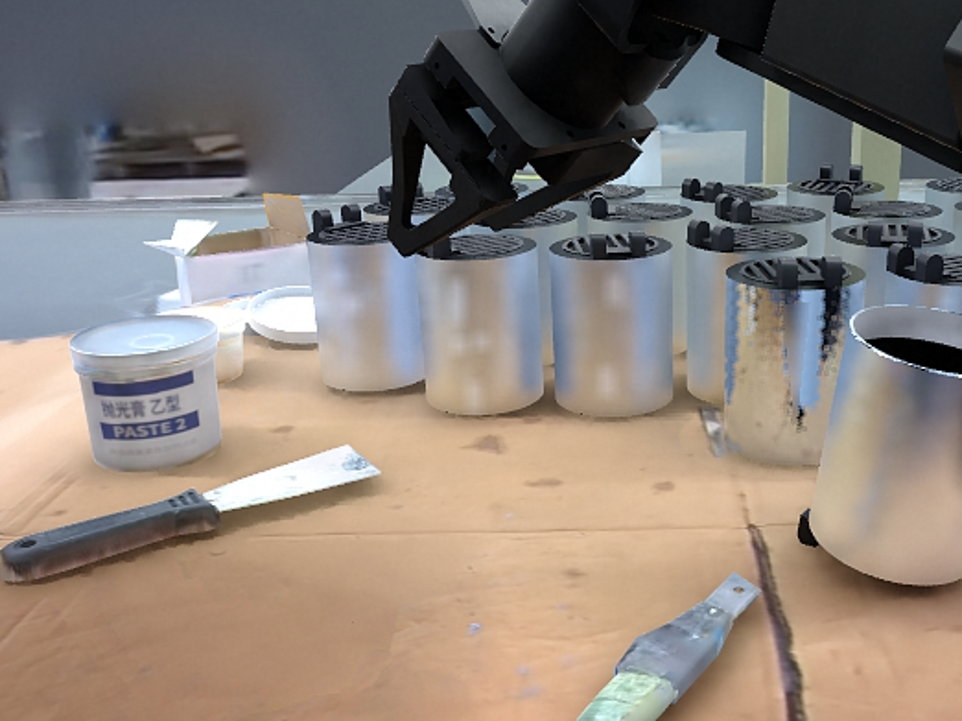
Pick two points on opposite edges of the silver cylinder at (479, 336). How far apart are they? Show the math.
Actual span ≈ 12.6 cm
Endpoints: (475, 234), (483, 414)
Span in pixels = √((483 - 475)² + (414 - 234)²) = 180 px
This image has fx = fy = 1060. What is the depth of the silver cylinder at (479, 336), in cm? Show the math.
Depth = focal length × actual span / span in pixels = 1060 × 12.6 / 180 = 74.2 cm
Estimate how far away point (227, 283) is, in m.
1.087
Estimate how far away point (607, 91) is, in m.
0.434
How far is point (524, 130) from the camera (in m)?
0.419
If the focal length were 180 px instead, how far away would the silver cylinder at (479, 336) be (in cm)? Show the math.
Depth = focal length × actual span / span in pixels = 180 × 12.6 / 180 = 12.6 cm
